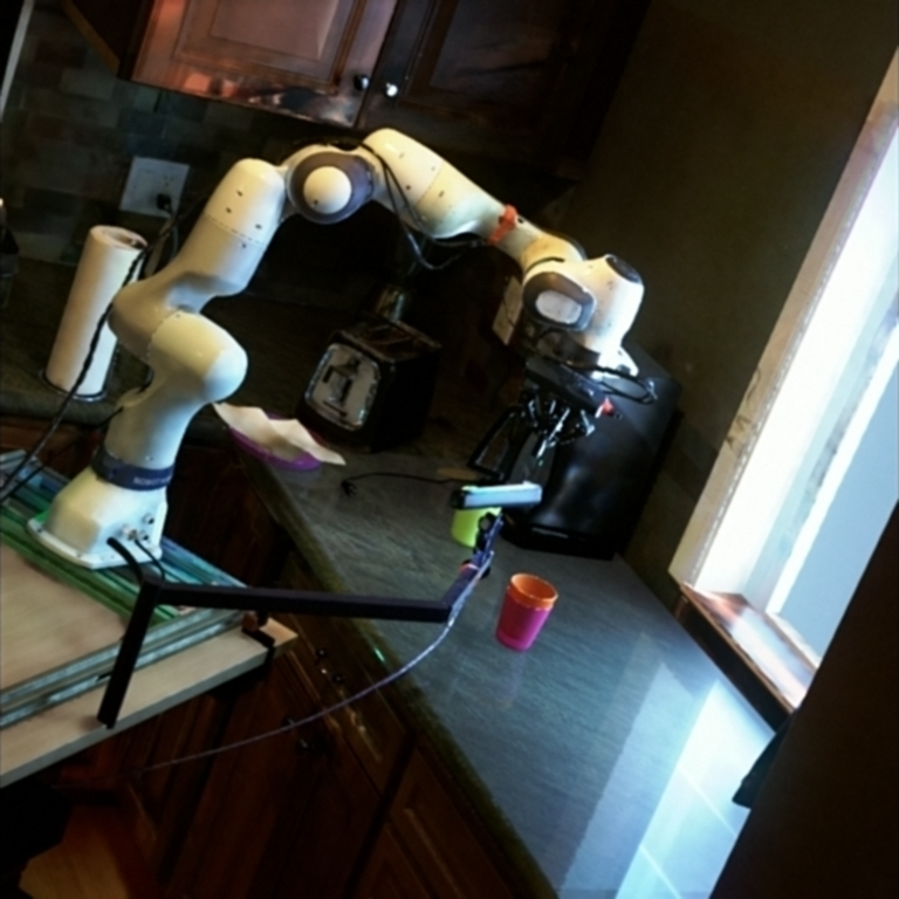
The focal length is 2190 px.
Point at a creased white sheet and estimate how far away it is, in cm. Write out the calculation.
Position in the image: (260, 432)
Edges: (216, 410), (343, 461)
Apparent span = sqrt((343 - 216)^2 + (461 - 410)^2) = 137 px
True span: about 23.9 cm
Distance = focal length * true span / apparent span = 2190 * 23.9 / 137 = 382.1 cm
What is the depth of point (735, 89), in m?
3.83
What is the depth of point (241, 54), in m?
3.79
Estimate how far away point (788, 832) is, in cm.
234.0
